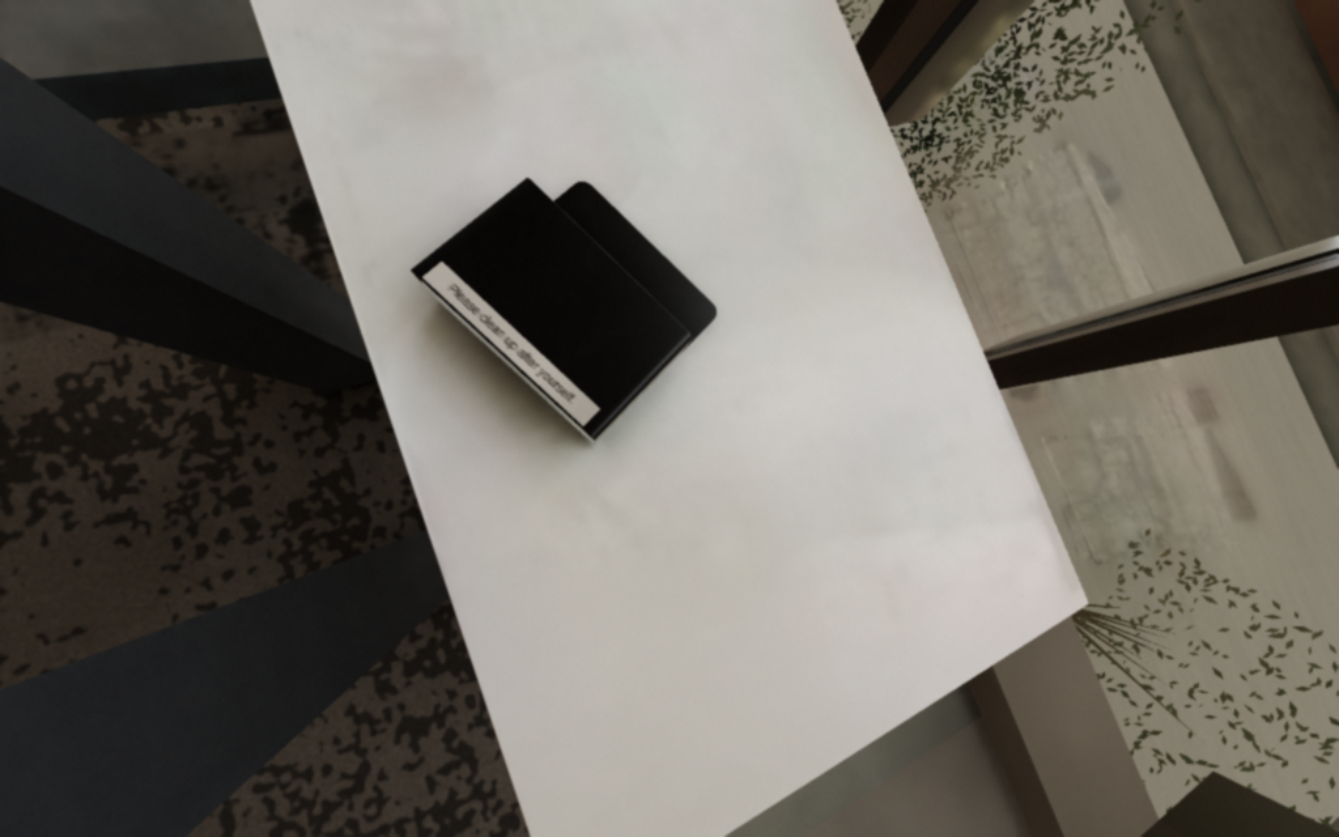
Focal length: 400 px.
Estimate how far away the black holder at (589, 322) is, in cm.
20.5
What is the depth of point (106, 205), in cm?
38.1
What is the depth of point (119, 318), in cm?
46.8
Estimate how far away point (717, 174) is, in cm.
27.9
